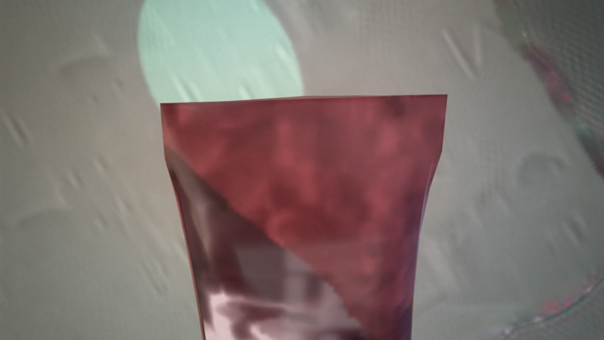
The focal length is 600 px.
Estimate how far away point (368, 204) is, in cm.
8.1
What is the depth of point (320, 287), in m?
0.09
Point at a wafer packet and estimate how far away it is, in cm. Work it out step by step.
Location: (316, 246)
Edges: (180, 220), (423, 217)
Apparent size = √((423 - 180)² + (220 - 217)²) = 243 px
Physical size ≈ 3.4 cm
Depth = focal length × physical size / apparent size = 600 × 3.4 / 243 = 8.4 cm
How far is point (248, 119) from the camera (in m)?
0.08
